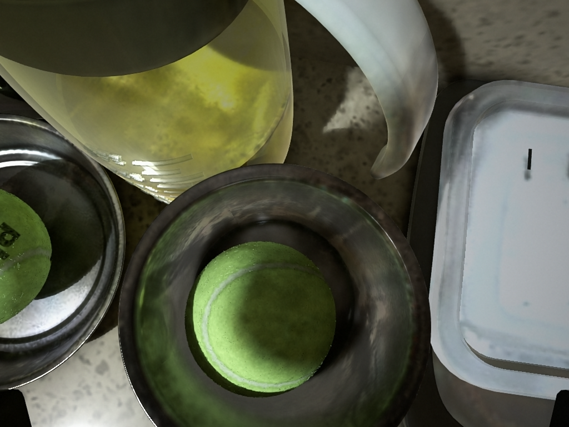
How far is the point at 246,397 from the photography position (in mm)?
181

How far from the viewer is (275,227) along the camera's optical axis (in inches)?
8.43

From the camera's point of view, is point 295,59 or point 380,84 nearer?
point 380,84

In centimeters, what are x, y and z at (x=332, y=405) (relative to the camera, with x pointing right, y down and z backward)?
(2.0, 7.8, -16.0)

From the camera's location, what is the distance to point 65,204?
8.27 inches

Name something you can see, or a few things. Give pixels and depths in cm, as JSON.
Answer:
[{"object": "tennis ball", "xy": [261, 291], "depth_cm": 14.7}]

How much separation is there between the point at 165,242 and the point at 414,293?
90mm

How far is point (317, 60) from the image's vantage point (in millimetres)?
231

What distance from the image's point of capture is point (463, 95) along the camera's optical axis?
8.72 inches

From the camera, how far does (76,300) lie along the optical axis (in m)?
0.203

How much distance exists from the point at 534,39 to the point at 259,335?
18.3 centimetres

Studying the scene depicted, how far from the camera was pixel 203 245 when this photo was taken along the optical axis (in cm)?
19.4

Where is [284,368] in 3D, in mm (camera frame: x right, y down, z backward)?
(0, 58, -147)

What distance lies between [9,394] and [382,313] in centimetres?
13.4

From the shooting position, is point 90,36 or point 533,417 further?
point 533,417

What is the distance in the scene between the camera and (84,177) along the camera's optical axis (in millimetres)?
211

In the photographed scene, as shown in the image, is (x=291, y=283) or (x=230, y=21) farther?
(x=291, y=283)

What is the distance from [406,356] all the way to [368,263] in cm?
4.6
